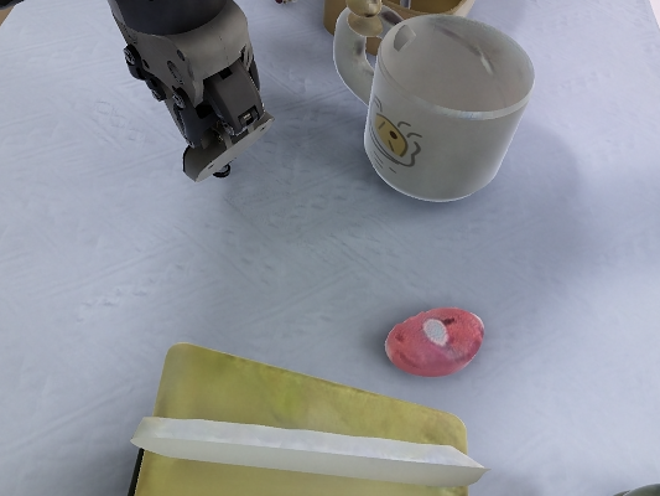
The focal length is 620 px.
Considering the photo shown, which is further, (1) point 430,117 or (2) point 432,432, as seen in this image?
(1) point 430,117

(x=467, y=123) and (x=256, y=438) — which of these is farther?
(x=467, y=123)

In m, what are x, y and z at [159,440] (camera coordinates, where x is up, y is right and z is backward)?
(-0.066, -0.058, -0.212)

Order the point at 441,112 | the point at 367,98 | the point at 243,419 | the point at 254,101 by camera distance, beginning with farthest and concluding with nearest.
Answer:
the point at 367,98
the point at 441,112
the point at 254,101
the point at 243,419

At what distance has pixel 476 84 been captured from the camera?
0.455m

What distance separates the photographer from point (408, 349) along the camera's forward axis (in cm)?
35.0

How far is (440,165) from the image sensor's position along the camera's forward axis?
395 mm

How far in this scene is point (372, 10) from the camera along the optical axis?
39.8cm

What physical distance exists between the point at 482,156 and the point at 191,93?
7.43 inches

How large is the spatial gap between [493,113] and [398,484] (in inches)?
8.84

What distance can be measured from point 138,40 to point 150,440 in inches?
8.07

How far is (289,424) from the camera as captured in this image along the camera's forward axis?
0.242 m

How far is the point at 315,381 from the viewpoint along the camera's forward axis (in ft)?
0.841

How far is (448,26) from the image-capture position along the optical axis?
1.397 ft

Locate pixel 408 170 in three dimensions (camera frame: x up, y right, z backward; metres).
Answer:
(0.051, 0.051, -0.406)

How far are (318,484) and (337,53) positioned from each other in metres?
0.320

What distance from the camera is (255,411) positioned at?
244 mm

